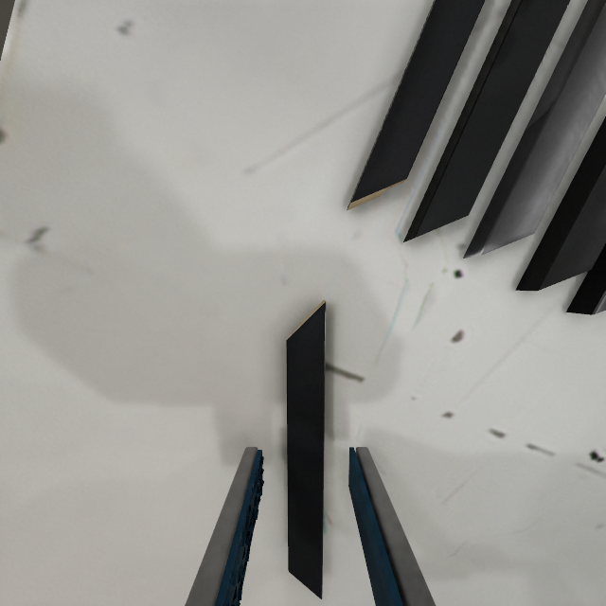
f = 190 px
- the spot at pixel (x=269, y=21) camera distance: 91 mm
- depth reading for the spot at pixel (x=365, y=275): 103 mm
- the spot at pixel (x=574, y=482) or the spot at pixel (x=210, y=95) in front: the spot at pixel (x=210, y=95)
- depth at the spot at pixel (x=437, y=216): 89 mm
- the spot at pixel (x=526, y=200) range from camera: 89 mm
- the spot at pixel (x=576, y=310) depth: 101 mm
